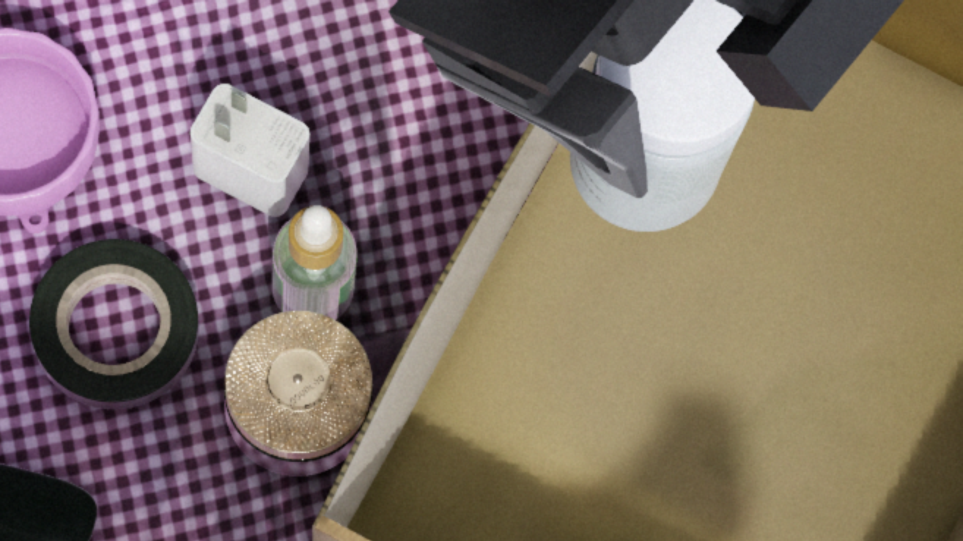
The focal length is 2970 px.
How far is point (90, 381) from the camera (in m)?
1.108
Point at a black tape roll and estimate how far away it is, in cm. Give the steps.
Position in the image: (117, 390)
Opposite edges: (29, 324), (199, 324)
Size in the image = 199 - 29 = 170 px
Real size ≈ 6.4 cm
Distance from the camera = focal length × real size / size in the image = 2970 × 6.4 / 170 = 111.8 cm
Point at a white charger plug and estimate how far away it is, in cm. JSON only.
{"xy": [255, 169], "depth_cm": 109.4}
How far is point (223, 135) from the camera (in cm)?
109.2
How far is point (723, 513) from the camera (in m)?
1.104
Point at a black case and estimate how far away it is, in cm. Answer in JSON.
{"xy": [13, 516], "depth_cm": 109.6}
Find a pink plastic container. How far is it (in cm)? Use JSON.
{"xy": [28, 120], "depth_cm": 114.4}
